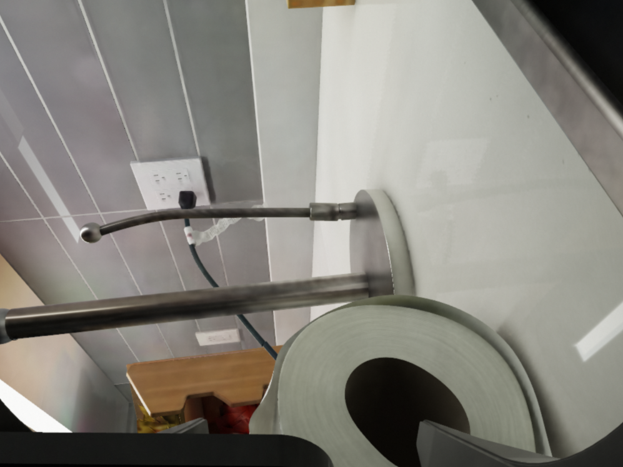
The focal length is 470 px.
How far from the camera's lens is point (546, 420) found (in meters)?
0.180

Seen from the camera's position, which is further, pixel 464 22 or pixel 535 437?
pixel 464 22

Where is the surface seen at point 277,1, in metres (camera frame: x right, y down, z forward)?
(-0.044, -0.296, 0.597)

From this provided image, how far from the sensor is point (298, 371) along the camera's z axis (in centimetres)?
18.9

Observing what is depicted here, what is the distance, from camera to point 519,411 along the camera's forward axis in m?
0.175

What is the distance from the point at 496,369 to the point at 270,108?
60.5cm

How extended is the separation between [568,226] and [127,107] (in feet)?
2.255

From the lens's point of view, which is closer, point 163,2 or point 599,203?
point 599,203

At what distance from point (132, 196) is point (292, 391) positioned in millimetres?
756

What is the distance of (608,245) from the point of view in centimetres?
13.9

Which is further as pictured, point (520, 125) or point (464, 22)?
point (464, 22)

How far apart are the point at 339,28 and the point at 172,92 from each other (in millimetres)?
300

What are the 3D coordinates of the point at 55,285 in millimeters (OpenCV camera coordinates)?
(-573, 117, 1041)

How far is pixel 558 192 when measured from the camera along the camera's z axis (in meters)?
0.160

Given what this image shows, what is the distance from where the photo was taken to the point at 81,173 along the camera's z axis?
0.798 m

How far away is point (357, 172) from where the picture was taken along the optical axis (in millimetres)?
487

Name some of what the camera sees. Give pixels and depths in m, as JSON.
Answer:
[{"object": "silver paper towel holder", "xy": [392, 263], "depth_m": 0.331}]

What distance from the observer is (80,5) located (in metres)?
0.584
